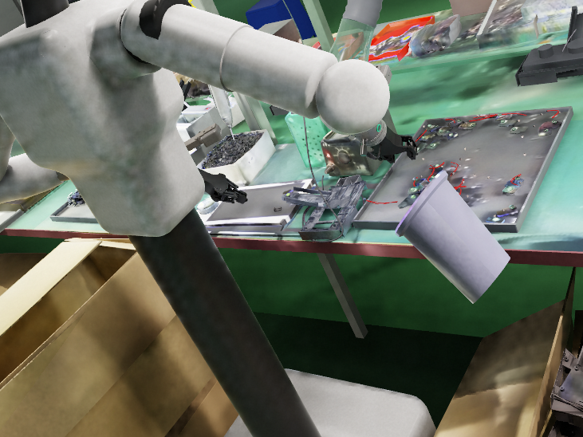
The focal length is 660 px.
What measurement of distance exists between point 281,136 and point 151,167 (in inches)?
31.55

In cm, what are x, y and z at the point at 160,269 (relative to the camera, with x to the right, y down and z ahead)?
(-23.2, 9.0, 117.1)

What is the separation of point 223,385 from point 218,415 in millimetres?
514

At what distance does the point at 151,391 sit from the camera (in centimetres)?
159.8

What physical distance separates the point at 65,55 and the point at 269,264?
187.0cm

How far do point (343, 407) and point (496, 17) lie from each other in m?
1.124

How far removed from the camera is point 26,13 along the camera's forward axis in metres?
0.980

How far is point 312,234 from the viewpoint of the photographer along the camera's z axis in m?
1.312

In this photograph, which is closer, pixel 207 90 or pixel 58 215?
pixel 58 215

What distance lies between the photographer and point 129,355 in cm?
152.2

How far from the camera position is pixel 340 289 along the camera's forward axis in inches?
80.07

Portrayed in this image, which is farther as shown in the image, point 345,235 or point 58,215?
point 58,215

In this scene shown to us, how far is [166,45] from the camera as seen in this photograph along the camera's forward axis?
0.846 m

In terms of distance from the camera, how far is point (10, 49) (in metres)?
0.941

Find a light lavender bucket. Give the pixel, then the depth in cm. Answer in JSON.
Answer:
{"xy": [425, 224], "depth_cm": 103.1}

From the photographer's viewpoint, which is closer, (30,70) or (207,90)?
(30,70)

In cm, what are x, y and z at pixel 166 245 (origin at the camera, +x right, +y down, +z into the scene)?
(-21.7, 4.6, 114.2)

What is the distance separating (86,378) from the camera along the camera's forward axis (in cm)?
144.4
